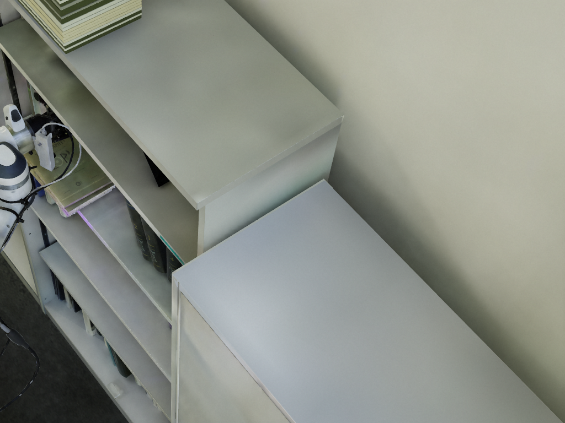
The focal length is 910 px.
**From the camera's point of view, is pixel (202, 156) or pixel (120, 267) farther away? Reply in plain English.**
Comparing how far pixel (120, 267) and pixel (202, 156) are from the camera, the farther is pixel (120, 267).

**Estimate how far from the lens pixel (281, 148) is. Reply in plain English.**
The estimated depth of pixel (281, 148) from the camera is 1.77 meters.

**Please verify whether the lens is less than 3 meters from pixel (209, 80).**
yes

